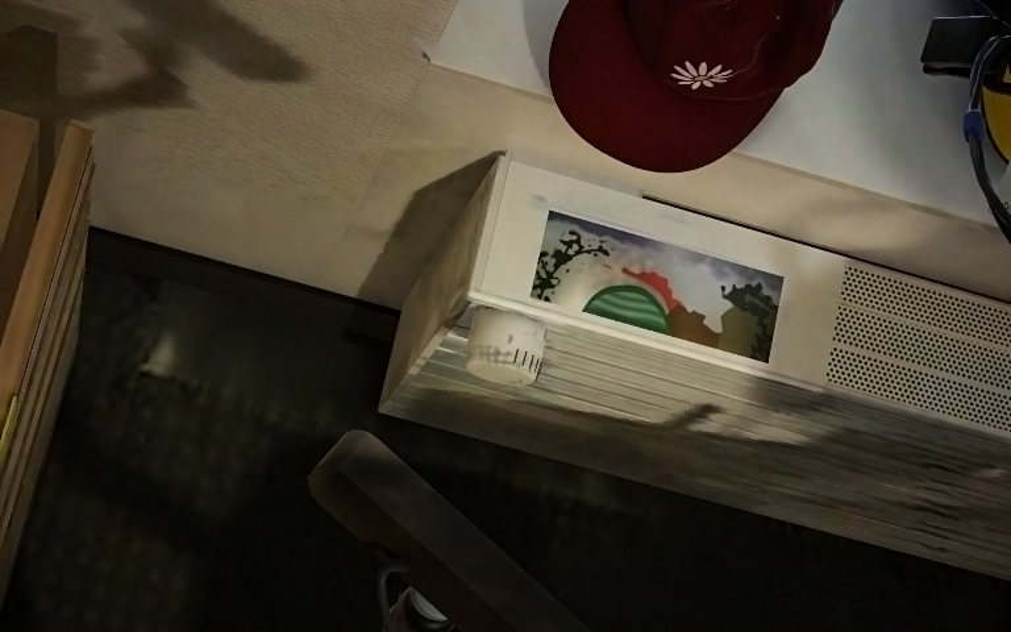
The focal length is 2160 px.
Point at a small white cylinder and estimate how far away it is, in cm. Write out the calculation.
Position in the image: (508, 348)
Opposite edges: (468, 338), (542, 356)
Size in the image = √((542 − 468)² + (356 − 338)²) = 76 px
Physical size ≈ 6.1 cm
Distance from the camera = focal length × physical size / size in the image = 2160 × 6.1 / 76 = 173.4 cm
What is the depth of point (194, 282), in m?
2.29
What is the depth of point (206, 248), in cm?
219.2
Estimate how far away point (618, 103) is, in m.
1.55
